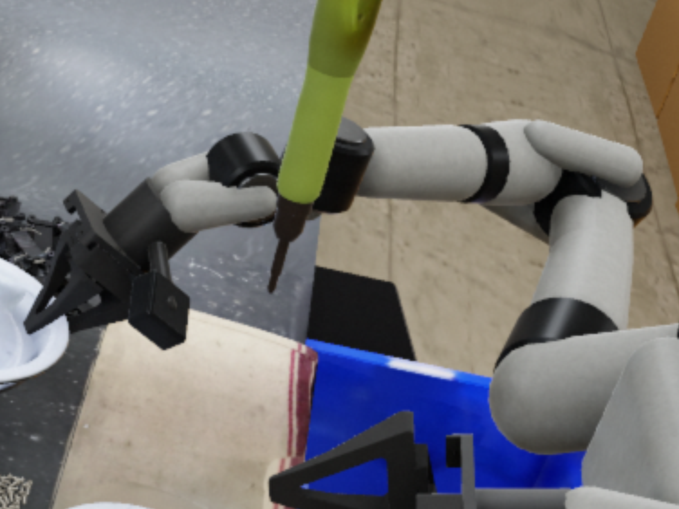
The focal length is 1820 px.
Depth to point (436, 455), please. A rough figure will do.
2.4 meters

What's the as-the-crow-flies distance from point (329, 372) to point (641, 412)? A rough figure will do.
1.2 meters

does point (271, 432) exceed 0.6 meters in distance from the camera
yes

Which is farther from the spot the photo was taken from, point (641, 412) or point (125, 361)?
point (125, 361)

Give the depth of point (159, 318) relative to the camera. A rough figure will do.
1.3 meters

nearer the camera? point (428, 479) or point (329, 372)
point (428, 479)

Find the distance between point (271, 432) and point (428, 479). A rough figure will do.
0.6 meters

